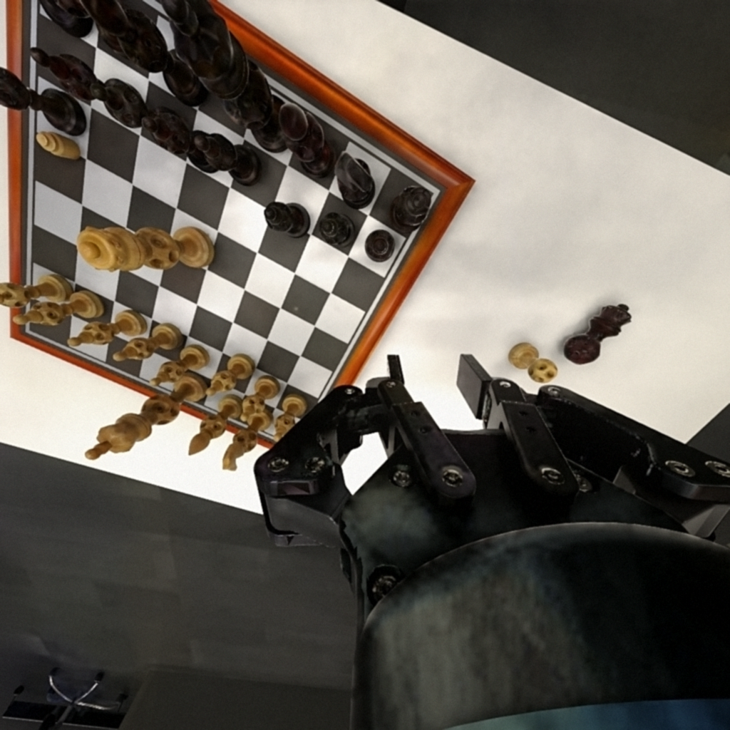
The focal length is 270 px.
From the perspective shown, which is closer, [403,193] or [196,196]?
[403,193]

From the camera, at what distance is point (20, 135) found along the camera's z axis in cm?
22.8

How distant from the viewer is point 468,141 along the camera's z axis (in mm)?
234

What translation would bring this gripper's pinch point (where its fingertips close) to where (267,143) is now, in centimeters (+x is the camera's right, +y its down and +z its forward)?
(-11.6, -18.0, 4.8)

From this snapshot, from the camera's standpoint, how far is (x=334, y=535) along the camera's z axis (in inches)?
2.87

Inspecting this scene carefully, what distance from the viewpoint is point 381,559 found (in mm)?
57

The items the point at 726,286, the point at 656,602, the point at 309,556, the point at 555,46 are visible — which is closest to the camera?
the point at 656,602

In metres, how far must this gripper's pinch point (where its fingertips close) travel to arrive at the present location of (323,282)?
0.152

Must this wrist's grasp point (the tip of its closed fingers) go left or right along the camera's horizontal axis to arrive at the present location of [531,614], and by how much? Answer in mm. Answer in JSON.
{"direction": "left", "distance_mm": 20}

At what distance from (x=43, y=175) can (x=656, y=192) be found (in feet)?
1.789

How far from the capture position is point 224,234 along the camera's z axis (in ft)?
0.832

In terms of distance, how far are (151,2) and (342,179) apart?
0.650ft

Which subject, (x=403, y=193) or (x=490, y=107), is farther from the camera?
(x=490, y=107)

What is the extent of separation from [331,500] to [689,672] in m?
0.064

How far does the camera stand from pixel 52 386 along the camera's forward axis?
35.0 cm

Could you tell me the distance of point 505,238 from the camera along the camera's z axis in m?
0.263

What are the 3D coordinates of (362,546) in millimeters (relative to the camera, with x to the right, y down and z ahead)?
(-1, 40, 60)

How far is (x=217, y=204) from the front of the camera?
0.244m

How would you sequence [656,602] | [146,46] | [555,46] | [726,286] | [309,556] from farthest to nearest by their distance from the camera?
[309,556], [555,46], [726,286], [146,46], [656,602]

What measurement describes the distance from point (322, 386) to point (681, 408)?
0.436 m

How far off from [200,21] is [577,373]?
411mm

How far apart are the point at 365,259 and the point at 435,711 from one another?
0.877 ft

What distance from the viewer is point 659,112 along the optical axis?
2.544 ft

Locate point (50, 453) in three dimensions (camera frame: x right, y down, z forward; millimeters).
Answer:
(-462, 130, 398)

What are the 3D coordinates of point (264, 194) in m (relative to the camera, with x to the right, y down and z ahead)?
(-0.088, -0.151, 0.239)

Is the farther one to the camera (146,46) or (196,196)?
(196,196)

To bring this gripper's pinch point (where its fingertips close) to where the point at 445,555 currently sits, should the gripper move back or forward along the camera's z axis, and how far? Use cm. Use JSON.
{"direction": "back", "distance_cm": 12.8}
